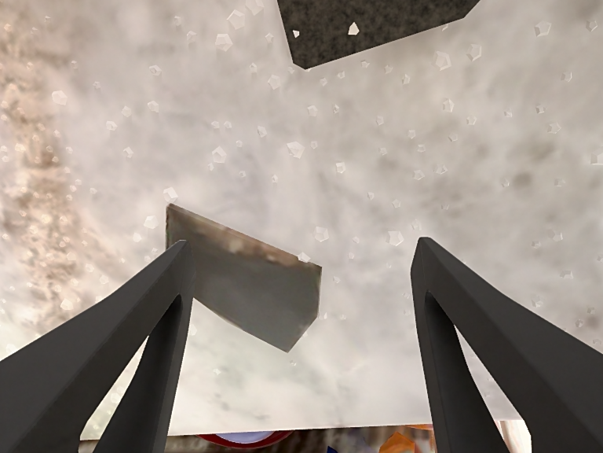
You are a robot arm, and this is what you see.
Q1. If I'm looking through this camera, how far away is the point at (497, 296)? Use cm. Answer in a sentence.
A1. The distance from the camera to the point at (497, 296) is 8.1 cm.

Q2. Depth reading at the point at (100, 443)? Use cm. Answer in a sentence.
A2. The distance between the camera and the point at (100, 443) comes out to 9.4 cm.

Q3. Would you say the point at (76, 353) is behind the point at (166, 432), depth-wise, from the camera's view?
A3. No

Q4. Compute the depth of the point at (227, 261) in camera coordinates. Use cm. Answer in a sentence.
A4. Measured from the camera, the point at (227, 261) is 20.5 cm away.

Q5. what depth is the point at (122, 413) at
Use cm. Tell me briefly.
A5. The depth at the point at (122, 413) is 9.7 cm.

Q6. What's the camera's distance to the point at (140, 421)? Use cm. Tell me briefly.
A6. The depth of the point at (140, 421) is 9.6 cm.

Q7. how far the point at (122, 413) from the point at (166, 432)
Use cm. Answer in a sentence.
A7. The point at (122, 413) and the point at (166, 432) are 1.2 cm apart.

